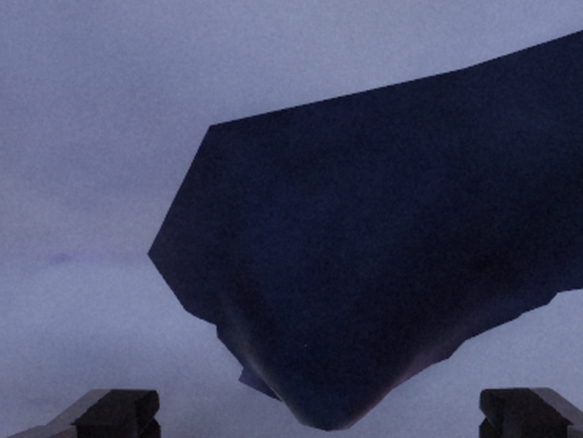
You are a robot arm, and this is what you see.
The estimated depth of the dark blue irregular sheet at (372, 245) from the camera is 116 mm.
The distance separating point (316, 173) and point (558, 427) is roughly 89 mm.
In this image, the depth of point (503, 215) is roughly 118 mm.
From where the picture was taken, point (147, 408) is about 81 mm away.
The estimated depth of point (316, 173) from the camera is 121 mm.
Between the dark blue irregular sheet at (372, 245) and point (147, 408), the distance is 76 mm.
